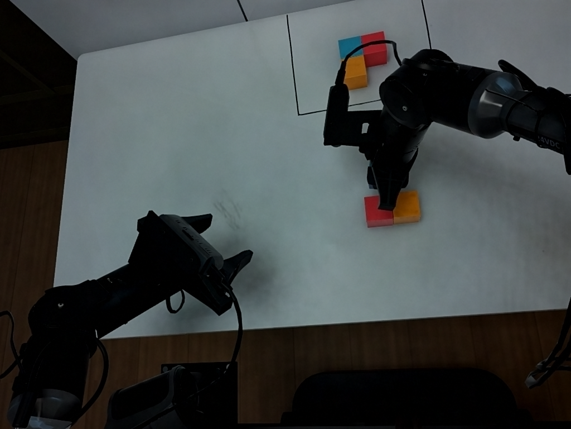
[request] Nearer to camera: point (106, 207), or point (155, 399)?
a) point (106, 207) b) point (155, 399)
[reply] b
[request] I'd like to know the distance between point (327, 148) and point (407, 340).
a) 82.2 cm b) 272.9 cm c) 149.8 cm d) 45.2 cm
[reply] a
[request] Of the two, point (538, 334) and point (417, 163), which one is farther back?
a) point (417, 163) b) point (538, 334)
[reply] b
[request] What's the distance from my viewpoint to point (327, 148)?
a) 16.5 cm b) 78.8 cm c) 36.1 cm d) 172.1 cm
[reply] b
